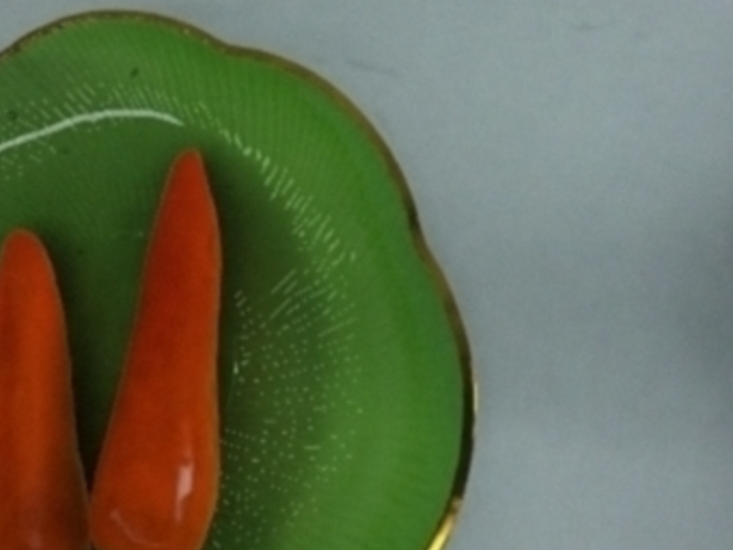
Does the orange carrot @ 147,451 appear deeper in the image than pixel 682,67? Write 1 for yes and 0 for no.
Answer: 0
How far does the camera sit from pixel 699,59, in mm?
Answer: 201 millimetres
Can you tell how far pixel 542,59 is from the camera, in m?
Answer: 0.20 metres
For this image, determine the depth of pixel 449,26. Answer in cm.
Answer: 20 centimetres
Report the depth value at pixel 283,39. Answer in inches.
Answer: 8 inches
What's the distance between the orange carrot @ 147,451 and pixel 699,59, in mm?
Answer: 226 millimetres
